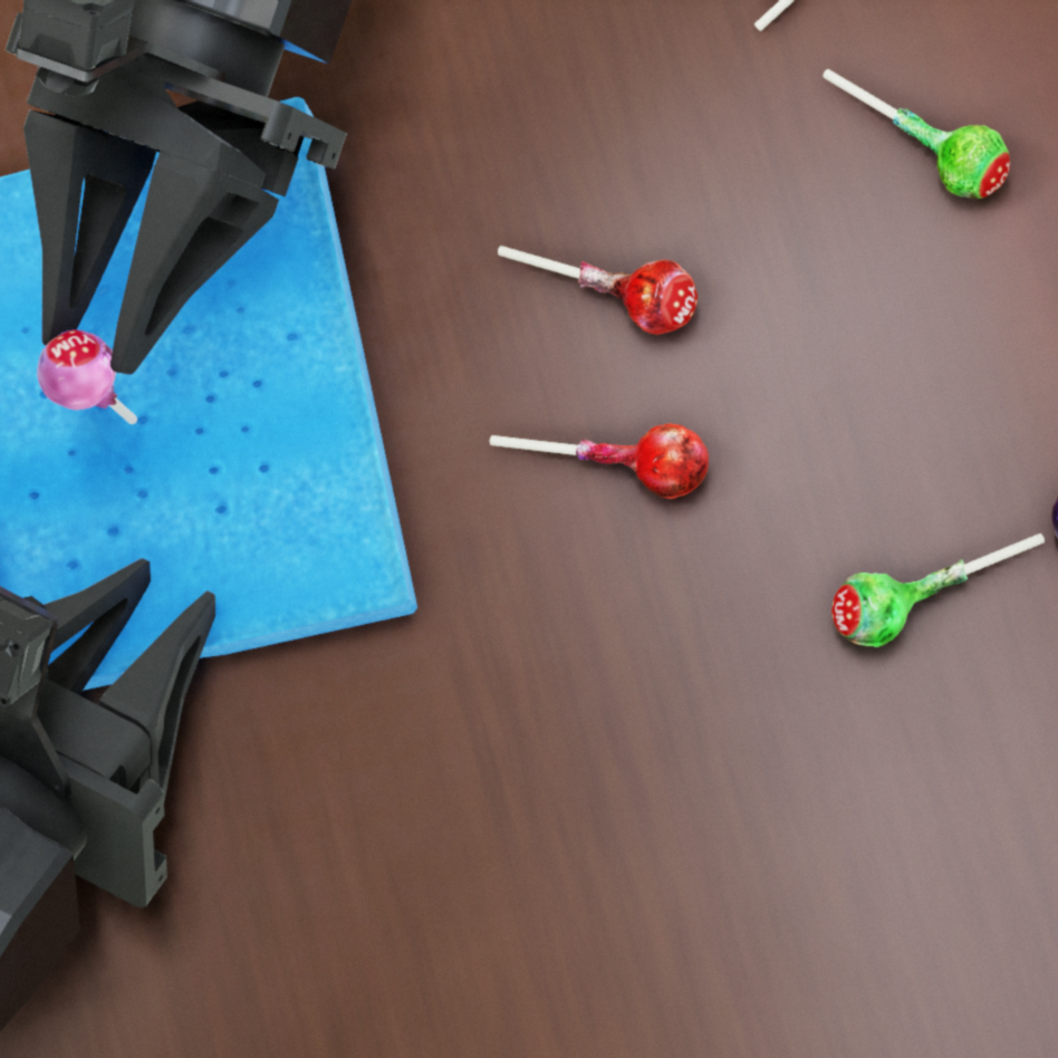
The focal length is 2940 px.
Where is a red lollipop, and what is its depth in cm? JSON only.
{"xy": [672, 474], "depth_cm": 102.9}
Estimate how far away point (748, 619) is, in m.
1.038
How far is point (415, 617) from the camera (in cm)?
105.3
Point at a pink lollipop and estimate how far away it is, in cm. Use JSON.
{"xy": [83, 357], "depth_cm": 97.3}
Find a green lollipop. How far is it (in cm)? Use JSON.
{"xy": [961, 167], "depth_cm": 103.9}
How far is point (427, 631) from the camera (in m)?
1.052
